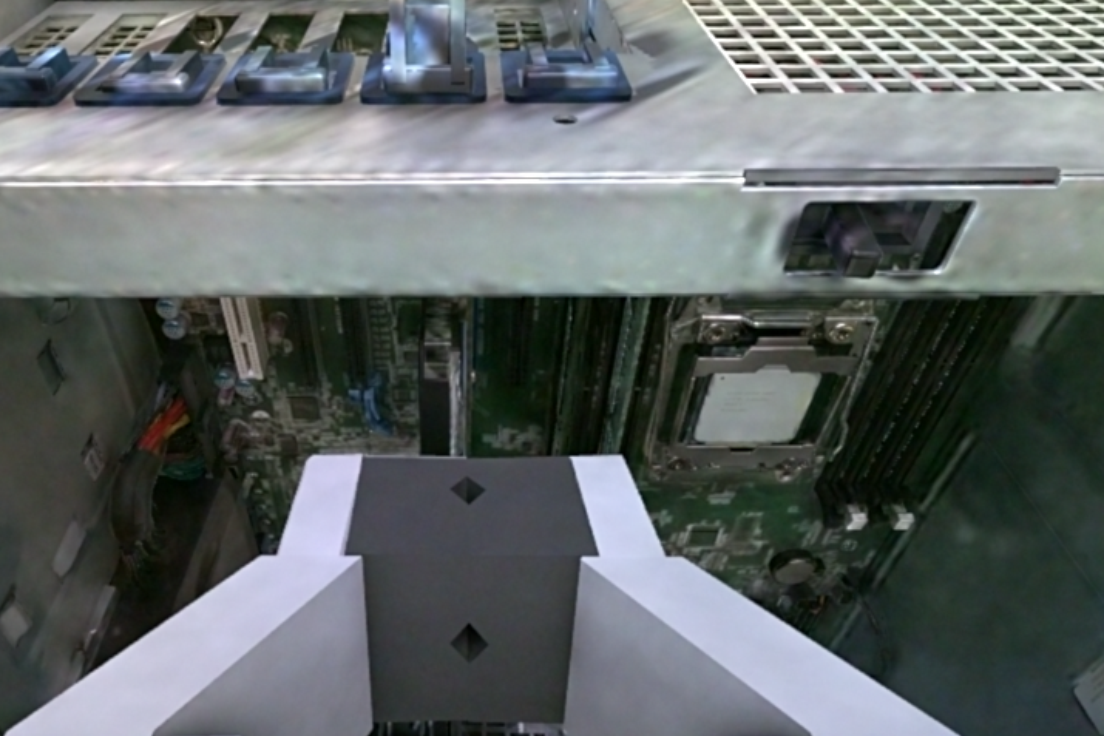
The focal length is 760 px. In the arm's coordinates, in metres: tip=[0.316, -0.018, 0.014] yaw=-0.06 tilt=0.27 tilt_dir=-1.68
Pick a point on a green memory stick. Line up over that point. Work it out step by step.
Green memory stick: pixel (616, 422)
Where the gripper would land: (461, 176)
Gap right in the picture ≈ 0.059 m
Gap up in the picture ≈ -0.134 m
Picture right, in the arm's axes = (cos(yaw), sin(yaw)) = (cos(-0.06), sin(-0.06)) = (0.998, -0.060)
Picture up, in the arm's axes = (-sin(yaw), cos(yaw)) = (0.060, 0.998)
Move = gap right · picture right + gap up · picture up = 0.059 · (0.998, -0.060) + (-0.134) · (0.060, 0.998) = (0.051, -0.137) m
Target = tip + move = (0.316, -0.018) + (0.051, -0.137) = (0.367, -0.155) m
Distance to move = √(0.051² + (-0.137)²) = 0.146 m
Lined up before the move (within 0.02 m)? 0.146 ≥ 0.02, so no
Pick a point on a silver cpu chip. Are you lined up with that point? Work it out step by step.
Silver cpu chip: pixel (757, 422)
Where the gripper would land: (461, 176)
Gap right in the picture ≈ 0.121 m
Gap up in the picture ≈ -0.151 m
Picture right, in the arm's axes = (cos(yaw), sin(yaw)) = (cos(-0.06), sin(-0.06)) = (0.998, -0.060)
Picture up, in the arm's axes = (-sin(yaw), cos(yaw)) = (0.060, 0.998)
Move = gap right · picture right + gap up · picture up = 0.121 · (0.998, -0.060) + (-0.151) · (0.060, 0.998) = (0.112, -0.158) m
Target = tip + move = (0.316, -0.018) + (0.112, -0.158) = (0.428, -0.176) m
Distance to move = √(0.112² + (-0.158)²) = 0.194 m
Lined up (within 0.02 m)? 0.194 ≥ 0.02, so no
